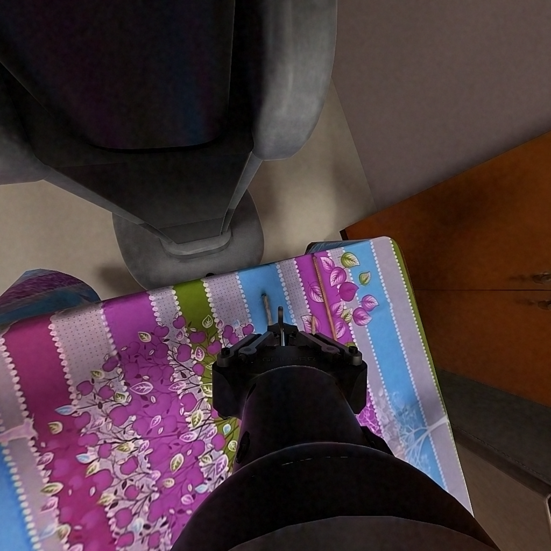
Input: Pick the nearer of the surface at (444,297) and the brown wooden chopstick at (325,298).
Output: brown wooden chopstick at (325,298)
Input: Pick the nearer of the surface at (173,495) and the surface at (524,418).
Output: surface at (173,495)
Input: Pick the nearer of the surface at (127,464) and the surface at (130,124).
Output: surface at (130,124)
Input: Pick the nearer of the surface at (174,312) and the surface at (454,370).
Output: surface at (174,312)
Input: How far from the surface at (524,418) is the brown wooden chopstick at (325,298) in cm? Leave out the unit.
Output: 100.0
